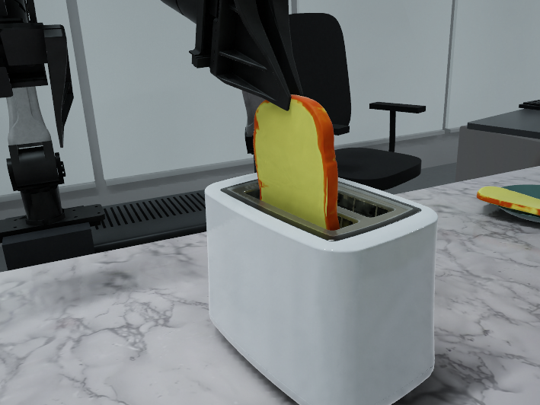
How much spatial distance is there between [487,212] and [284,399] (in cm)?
57.8

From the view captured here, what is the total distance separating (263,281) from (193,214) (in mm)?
774

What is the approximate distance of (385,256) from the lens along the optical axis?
0.366 meters

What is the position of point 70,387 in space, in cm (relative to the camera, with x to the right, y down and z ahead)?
(-19.2, 17.7, 47.5)

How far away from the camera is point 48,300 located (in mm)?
633

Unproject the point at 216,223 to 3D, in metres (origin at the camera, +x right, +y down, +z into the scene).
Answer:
(-0.051, 0.020, 0.474)

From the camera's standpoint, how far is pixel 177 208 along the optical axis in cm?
121.0

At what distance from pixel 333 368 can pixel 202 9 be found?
0.308 meters

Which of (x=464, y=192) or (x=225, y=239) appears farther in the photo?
(x=464, y=192)

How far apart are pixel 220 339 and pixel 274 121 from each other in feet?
0.837

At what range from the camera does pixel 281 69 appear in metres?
0.414

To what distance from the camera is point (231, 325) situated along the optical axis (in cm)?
48.7

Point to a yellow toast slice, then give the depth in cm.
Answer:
[528,203], 80.4 cm

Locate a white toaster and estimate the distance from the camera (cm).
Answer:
(315, 293), 36.8 cm

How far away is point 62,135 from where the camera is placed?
1.794 feet

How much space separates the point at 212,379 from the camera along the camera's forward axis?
18.81 inches

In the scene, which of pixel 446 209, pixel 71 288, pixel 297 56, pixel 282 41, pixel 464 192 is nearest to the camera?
pixel 282 41

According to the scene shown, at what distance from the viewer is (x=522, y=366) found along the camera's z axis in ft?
1.570

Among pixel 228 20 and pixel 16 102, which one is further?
pixel 16 102
